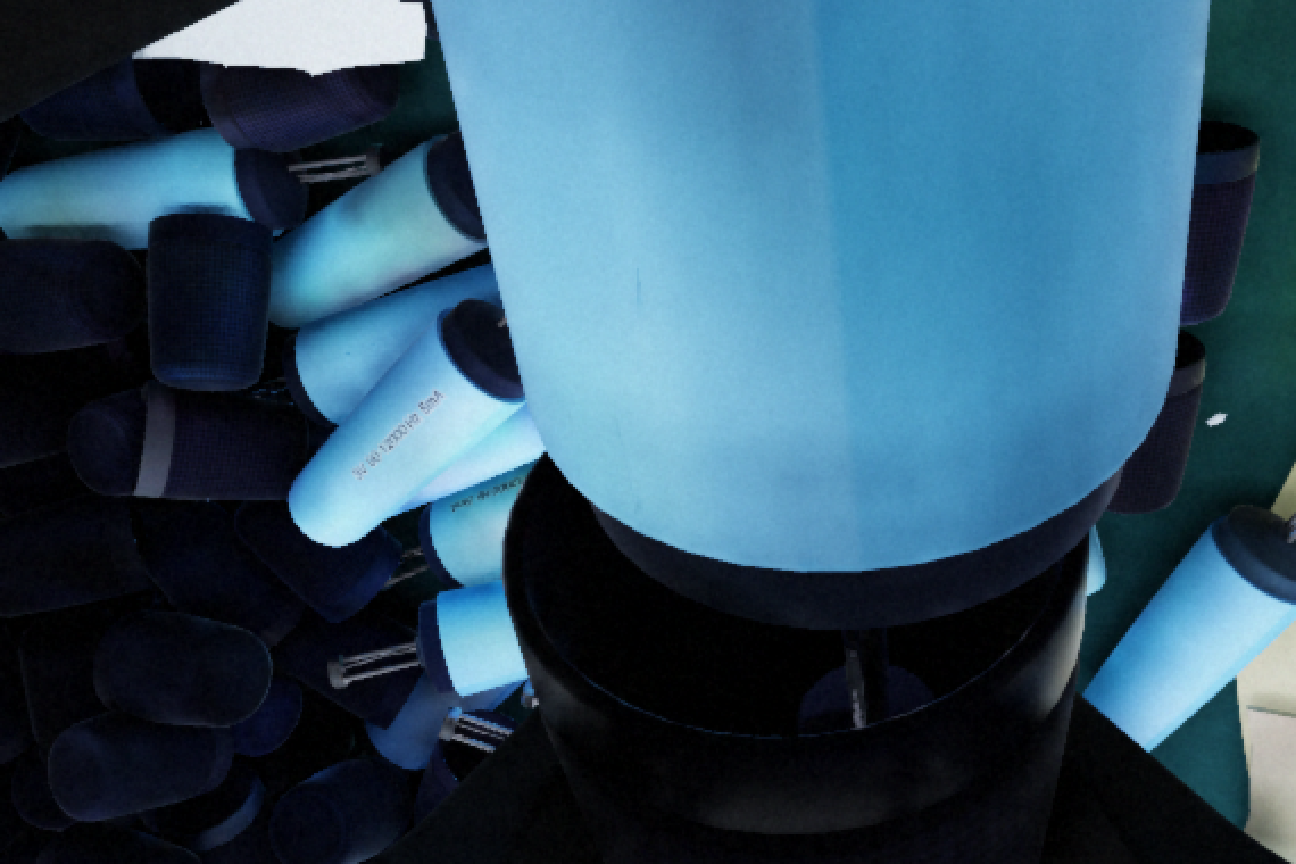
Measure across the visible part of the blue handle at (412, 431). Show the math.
Physical span: about 3.3 cm
Opposite edges: (370, 388), (449, 468)
Span in the image = sqrt((449 - 370)^2 + (468 - 388)^2) = 112 px
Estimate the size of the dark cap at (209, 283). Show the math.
Physical span: about 5.3 cm
Opposite edges: (209, 213), (209, 390)
Span in the image = 390 - 213 = 177 px
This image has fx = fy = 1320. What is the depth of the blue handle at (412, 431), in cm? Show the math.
Distance = focal length * physical span / span in the image = 1320 * 3.3 / 112 = 38.9 cm
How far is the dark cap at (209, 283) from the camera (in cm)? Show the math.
Distance = focal length * physical span / span in the image = 1320 * 5.3 / 177 = 39.5 cm
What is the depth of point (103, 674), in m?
0.426
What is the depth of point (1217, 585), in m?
0.388
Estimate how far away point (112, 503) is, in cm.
43.4
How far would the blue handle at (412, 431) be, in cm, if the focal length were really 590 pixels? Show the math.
Distance = focal length * physical span / span in the image = 590 * 3.3 / 112 = 17.4 cm
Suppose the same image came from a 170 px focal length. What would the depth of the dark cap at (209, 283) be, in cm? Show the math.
Distance = focal length * physical span / span in the image = 170 * 5.3 / 177 = 5.1 cm
